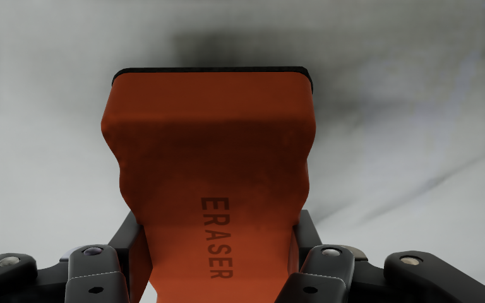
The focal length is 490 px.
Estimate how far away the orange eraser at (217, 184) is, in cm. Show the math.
Real span ≈ 5.4 cm
Edge pixels: (119, 184), (309, 184)
Apparent span = 309 - 119 = 190 px
Distance = focal length · real span / apparent span = 490 · 5.4 / 190 = 13.9 cm
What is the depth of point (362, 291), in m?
0.118
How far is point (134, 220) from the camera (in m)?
0.156
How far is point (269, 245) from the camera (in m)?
0.160
